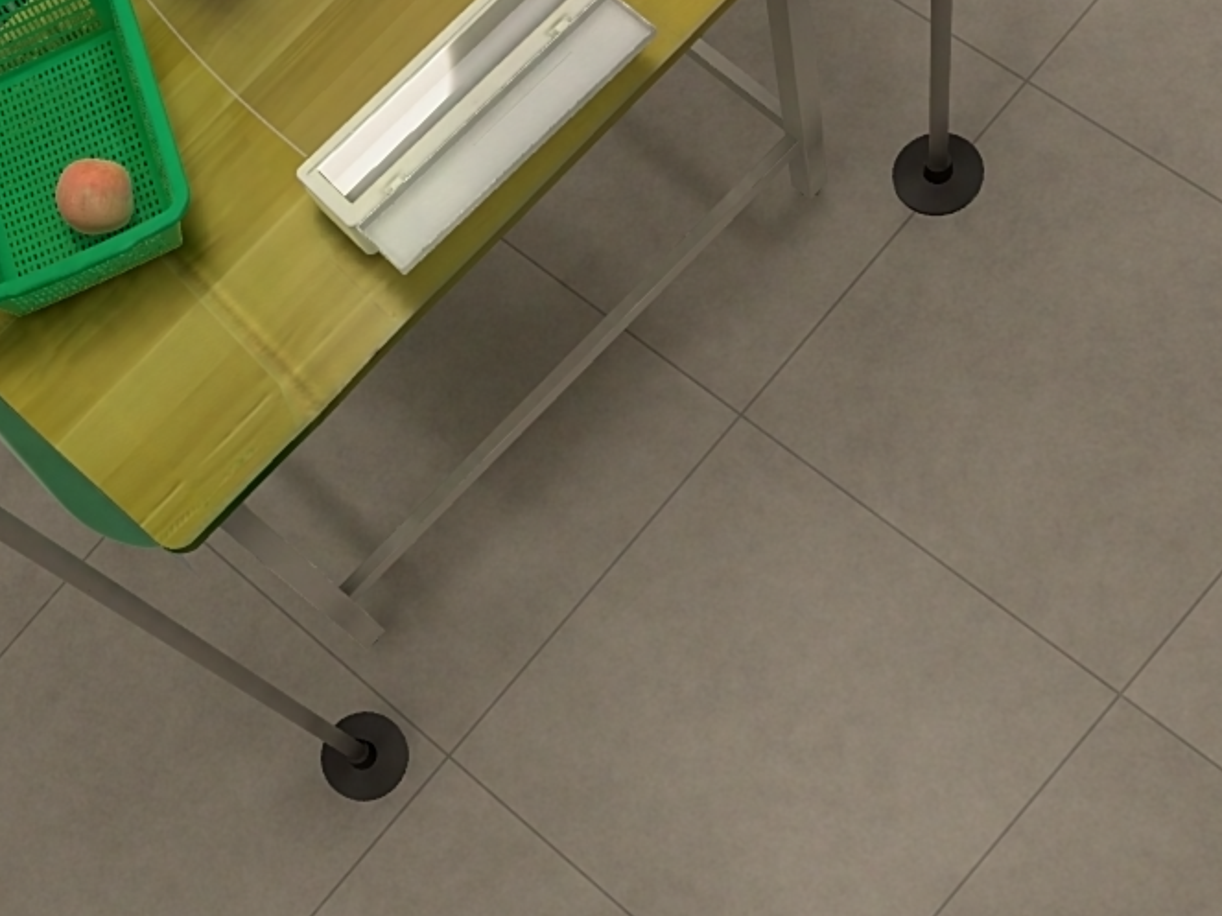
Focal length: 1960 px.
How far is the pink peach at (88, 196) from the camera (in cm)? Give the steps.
Actual size ≈ 7.8 cm
Opposite edges: (55, 196), (132, 196)
Size in pixels = 132 − 55 = 77 px
Depth = focal length × actual size / size in pixels = 1960 × 7.8 / 77 = 198.5 cm
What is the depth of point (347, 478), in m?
2.74
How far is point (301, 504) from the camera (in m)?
2.74
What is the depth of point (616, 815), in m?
2.52
